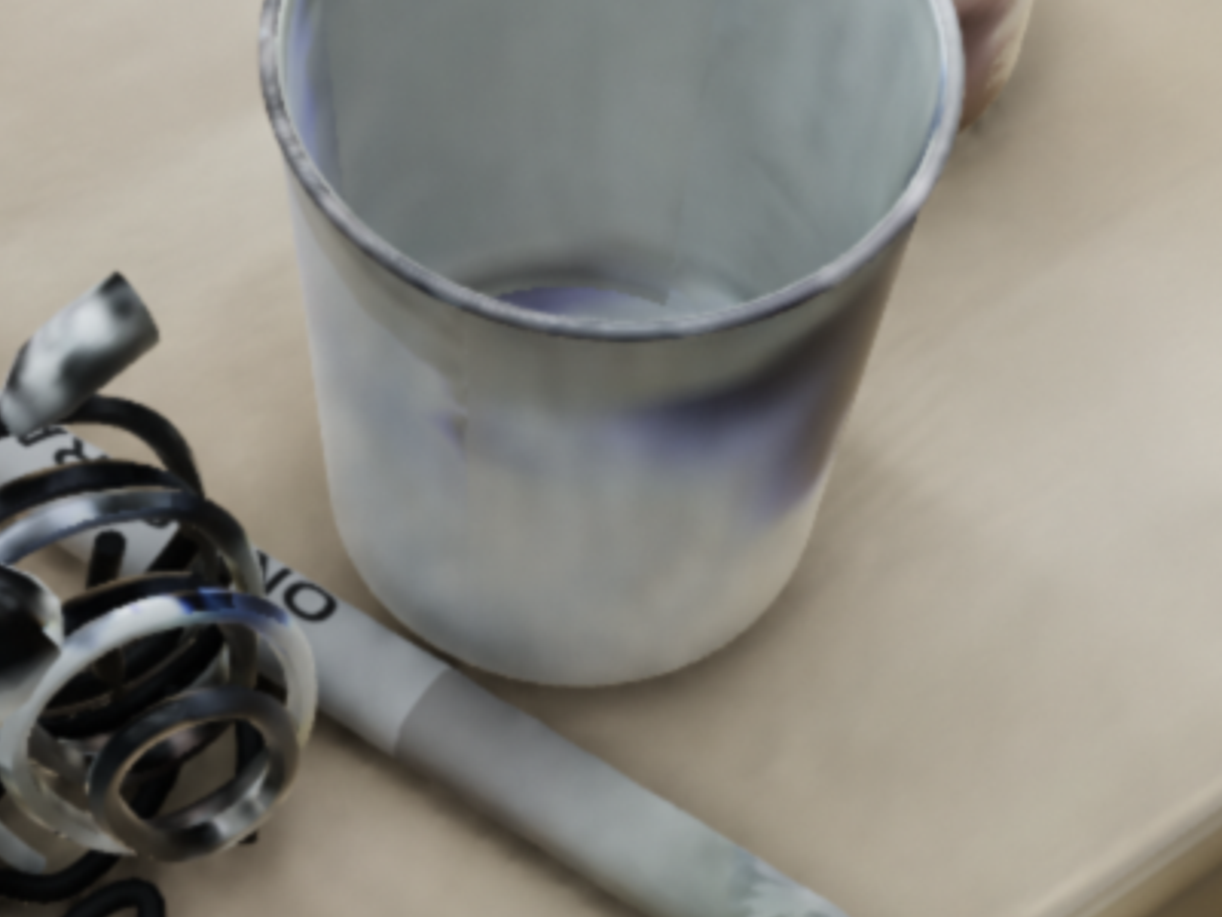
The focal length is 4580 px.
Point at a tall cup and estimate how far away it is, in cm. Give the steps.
Position in the image: (517, 322)
Edge pixels: (265, 110), (876, 336)
Apparent size = √((876 − 265)² + (336 − 110)²) = 651 px
Actual size ≈ 9.4 cm
Distance from the camera = focal length × actual size ÷ apparent size = 4580 × 9.4 ÷ 651 = 66.1 cm
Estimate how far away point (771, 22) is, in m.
0.702
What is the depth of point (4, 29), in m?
0.792
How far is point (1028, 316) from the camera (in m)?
0.769
